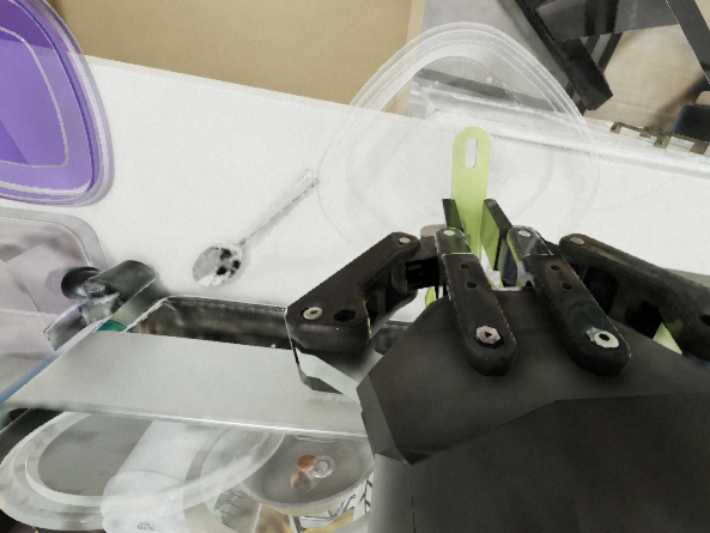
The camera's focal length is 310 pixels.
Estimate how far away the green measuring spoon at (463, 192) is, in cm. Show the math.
True size: about 1.8 cm
Edge pixels: (450, 191), (485, 194)
Size in the image = sqrt((485 - 450)^2 + (194 - 191)^2) = 35 px
Depth = focal length * true size / size in the image = 310 * 1.8 / 35 = 15.9 cm
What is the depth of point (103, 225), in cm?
28.8
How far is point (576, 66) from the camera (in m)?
0.890
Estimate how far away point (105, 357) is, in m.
0.236
